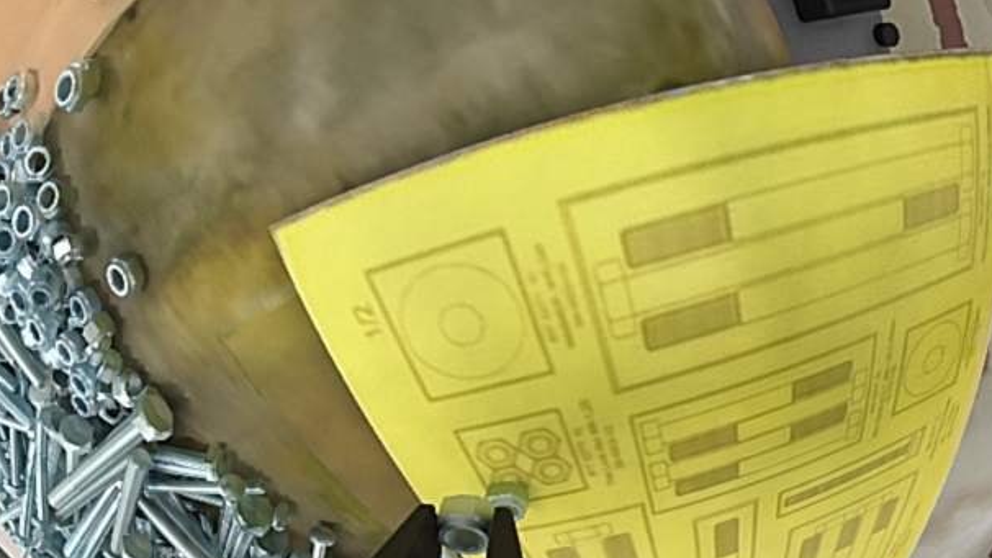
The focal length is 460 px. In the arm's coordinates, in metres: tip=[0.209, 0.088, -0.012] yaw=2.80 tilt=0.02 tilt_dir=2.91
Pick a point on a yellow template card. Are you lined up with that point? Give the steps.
Yellow template card: pixel (724, 413)
Where the gripper would land: (481, 420)
Error right in the picture ~ 0.069 m
Error up in the picture ~ -0.001 m
Picture right, in the arm's axes = (cos(yaw), sin(yaw)) = (cos(2.80), sin(2.80)) = (-0.942, 0.335)
Picture up, in the arm's axes = (-sin(yaw), cos(yaw)) = (-0.335, -0.942)
Move = error right * picture right + error up * picture up = 0.069 * (-0.942, 0.335) + (-0.001) * (-0.335, -0.942) = (-0.065, 0.024) m
New position = tip + move = (0.209, 0.088) + (-0.065, 0.024) = (0.144, 0.112) m
Length of the move = sqrt((-0.065)**2 + 0.024**2) = 0.069 m
Lined up (within 0.02 m)? 0.069 >= 0.02, so no
